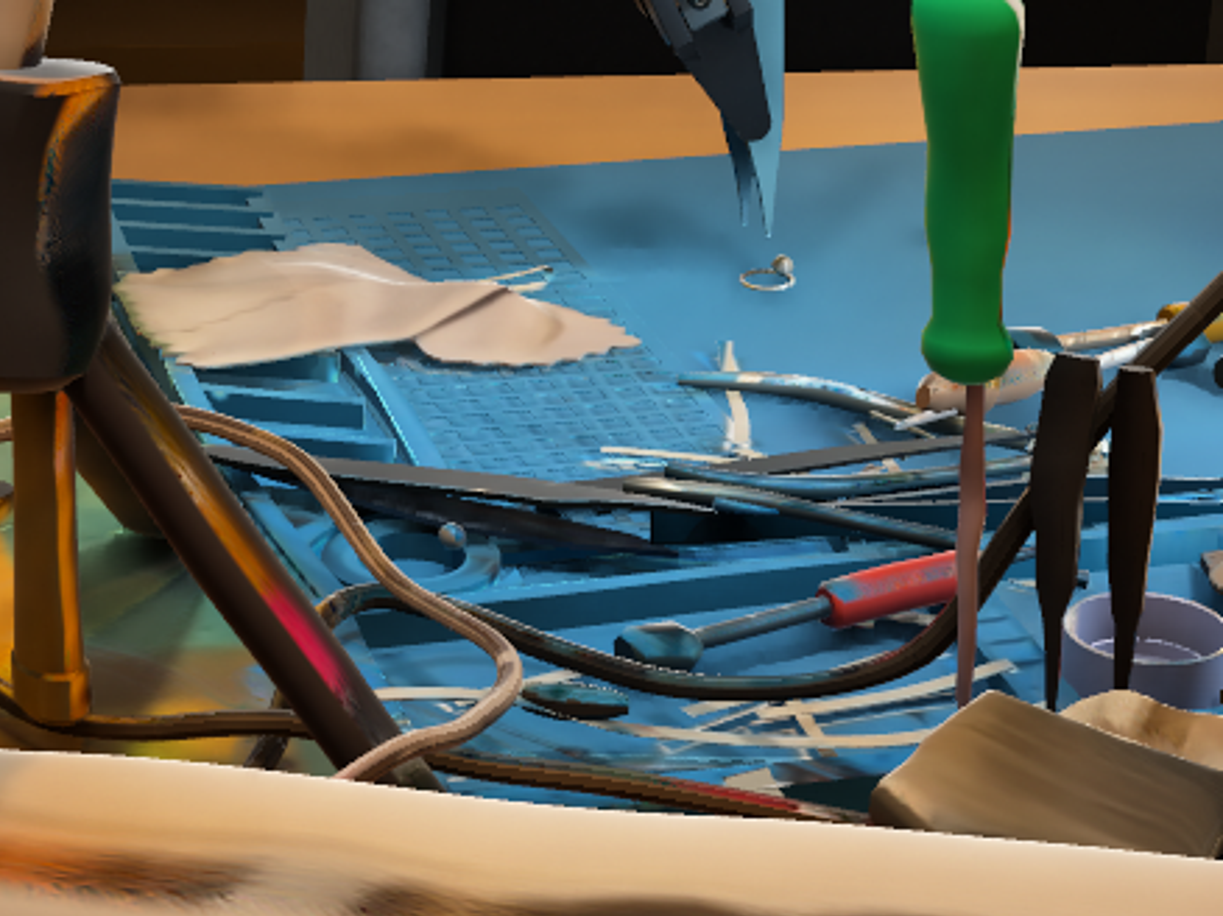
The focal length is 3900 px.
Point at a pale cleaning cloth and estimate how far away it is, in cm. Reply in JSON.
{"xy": [503, 330], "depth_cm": 87.0}
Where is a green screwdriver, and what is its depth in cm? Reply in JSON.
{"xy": [989, 37], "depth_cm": 61.3}
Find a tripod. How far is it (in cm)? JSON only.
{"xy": [6, 157], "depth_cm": 62.5}
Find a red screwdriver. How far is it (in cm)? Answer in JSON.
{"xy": [892, 579], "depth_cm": 73.0}
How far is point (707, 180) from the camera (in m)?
0.984
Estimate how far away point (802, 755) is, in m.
0.691
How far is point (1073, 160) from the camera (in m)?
1.009
